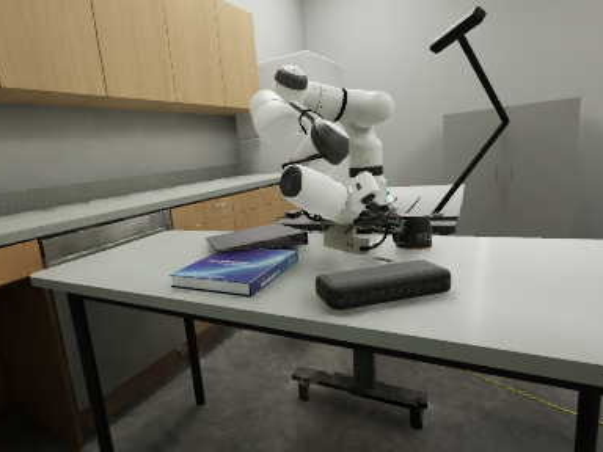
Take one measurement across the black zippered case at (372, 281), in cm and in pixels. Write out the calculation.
Real span ~ 23.6 cm
Endpoints: (315, 291), (447, 268)
Apparent span = sqrt((447 - 315)**2 + (291 - 268)**2) = 134 px
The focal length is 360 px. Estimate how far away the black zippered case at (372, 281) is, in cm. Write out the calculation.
Depth = focal length * real span / apparent span = 360 * 23.6 / 134 = 63.4 cm
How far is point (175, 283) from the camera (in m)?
0.819
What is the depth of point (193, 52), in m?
2.227
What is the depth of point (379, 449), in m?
1.220
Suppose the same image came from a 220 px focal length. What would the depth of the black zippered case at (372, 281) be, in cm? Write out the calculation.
Depth = focal length * real span / apparent span = 220 * 23.6 / 134 = 38.7 cm
